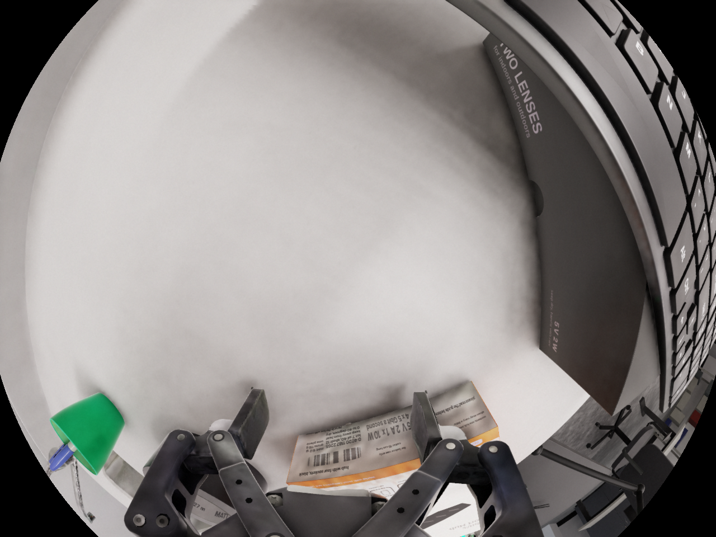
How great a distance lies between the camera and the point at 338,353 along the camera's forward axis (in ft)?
0.456

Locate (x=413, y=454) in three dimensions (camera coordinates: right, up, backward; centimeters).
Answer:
(2.9, -9.8, -10.9)

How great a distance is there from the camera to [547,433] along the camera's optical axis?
0.161m

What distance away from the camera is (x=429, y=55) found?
0.333 ft

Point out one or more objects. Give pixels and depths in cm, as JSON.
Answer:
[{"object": "green cup", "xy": [106, 415], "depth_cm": 14.4}]

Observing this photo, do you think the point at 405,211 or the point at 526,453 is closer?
the point at 405,211

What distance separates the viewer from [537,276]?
0.419 feet

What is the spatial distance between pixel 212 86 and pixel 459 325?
7.83 inches

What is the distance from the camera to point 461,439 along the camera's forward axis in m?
0.093

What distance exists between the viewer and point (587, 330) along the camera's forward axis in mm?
88

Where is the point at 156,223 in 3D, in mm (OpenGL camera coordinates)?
(-124, 28, -124)

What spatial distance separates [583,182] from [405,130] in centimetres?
8.7

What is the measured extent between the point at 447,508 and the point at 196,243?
0.247m

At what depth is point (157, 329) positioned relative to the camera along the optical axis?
0.458ft

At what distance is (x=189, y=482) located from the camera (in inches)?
2.80

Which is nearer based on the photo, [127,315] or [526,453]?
[127,315]

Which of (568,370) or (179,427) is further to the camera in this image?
(179,427)

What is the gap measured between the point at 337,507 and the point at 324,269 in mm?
106
